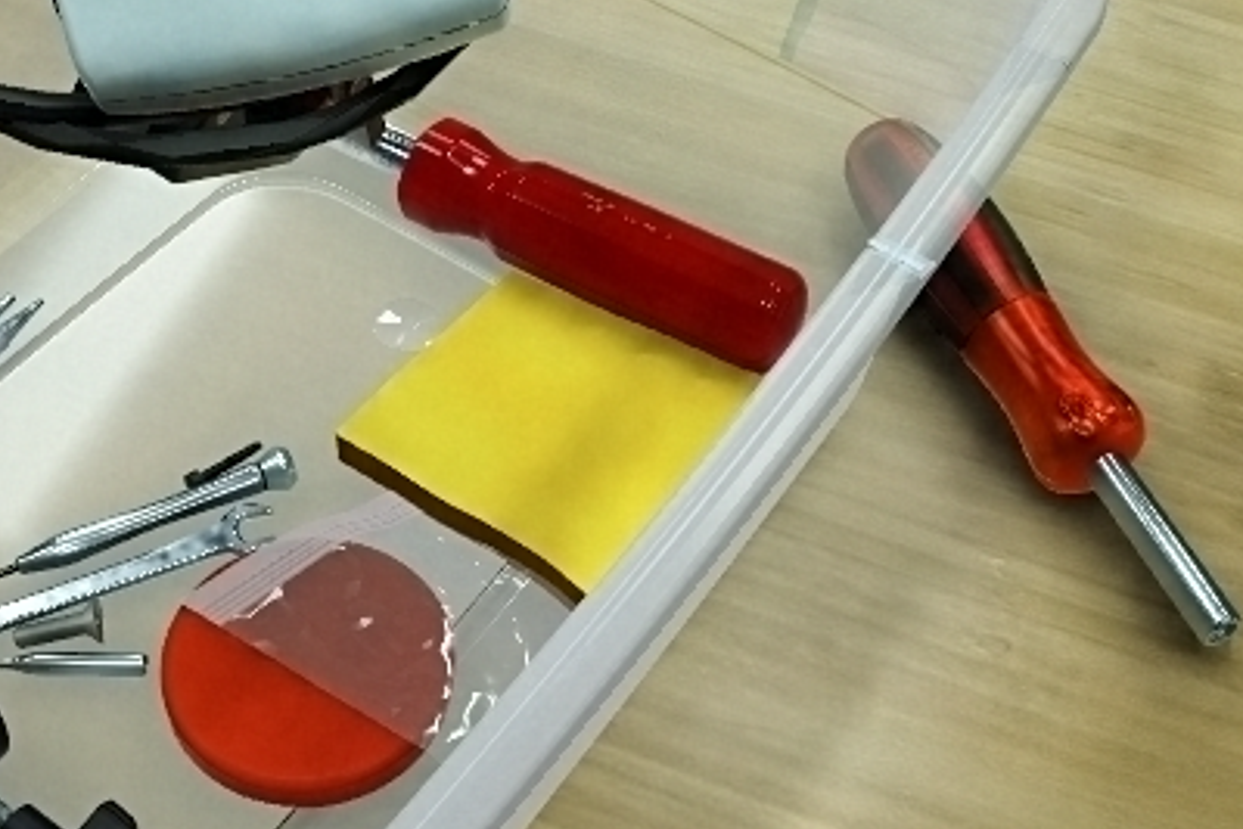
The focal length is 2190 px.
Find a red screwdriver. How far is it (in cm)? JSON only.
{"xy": [1079, 408], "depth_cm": 50.8}
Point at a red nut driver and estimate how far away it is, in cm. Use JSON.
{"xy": [654, 253], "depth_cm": 53.1}
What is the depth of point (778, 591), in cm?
50.1
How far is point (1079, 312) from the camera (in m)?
0.57
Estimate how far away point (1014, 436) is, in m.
0.54
